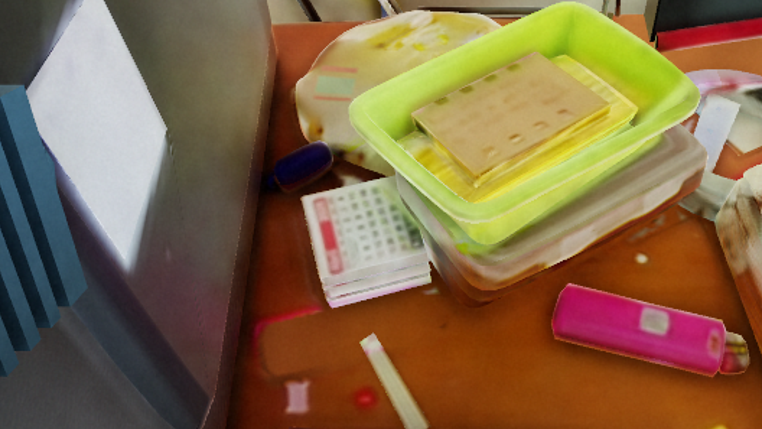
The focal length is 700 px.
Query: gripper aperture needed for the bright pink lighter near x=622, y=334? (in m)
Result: 0.024 meters
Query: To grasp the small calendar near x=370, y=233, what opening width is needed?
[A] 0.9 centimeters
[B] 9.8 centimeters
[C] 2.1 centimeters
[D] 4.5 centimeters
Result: D
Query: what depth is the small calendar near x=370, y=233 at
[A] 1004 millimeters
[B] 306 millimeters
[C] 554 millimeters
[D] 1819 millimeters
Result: B
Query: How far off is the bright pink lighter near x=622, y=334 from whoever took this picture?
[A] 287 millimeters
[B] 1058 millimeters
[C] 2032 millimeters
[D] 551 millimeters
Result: A
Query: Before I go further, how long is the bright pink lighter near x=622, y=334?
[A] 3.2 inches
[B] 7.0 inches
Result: A
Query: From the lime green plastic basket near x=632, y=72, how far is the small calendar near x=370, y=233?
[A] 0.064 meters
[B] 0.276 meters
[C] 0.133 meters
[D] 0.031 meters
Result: C
